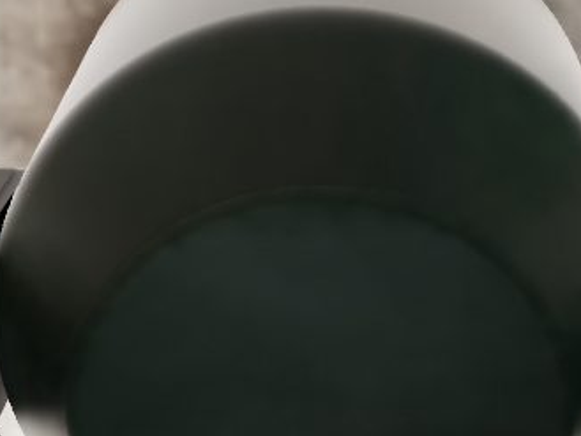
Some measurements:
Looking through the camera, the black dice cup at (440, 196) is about 4.2 inches away.
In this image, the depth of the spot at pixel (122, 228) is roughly 4.4 inches.
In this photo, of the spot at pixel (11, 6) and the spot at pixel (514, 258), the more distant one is the spot at pixel (11, 6).
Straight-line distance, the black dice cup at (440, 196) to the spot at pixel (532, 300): 0.5 inches.
